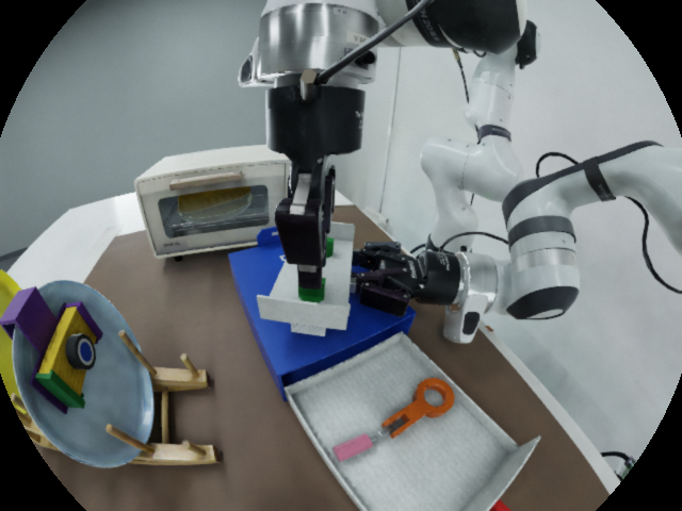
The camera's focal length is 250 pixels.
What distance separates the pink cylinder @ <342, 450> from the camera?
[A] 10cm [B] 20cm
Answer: [B] 20cm
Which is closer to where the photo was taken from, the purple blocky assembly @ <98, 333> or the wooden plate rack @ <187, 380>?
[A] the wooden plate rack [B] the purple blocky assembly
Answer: [B] the purple blocky assembly
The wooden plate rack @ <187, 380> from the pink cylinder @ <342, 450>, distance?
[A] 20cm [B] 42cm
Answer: [A] 20cm
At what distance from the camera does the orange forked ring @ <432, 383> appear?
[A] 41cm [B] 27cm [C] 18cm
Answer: [B] 27cm
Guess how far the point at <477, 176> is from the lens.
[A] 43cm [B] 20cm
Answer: [A] 43cm
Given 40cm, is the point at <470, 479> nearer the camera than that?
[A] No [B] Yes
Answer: [B] Yes
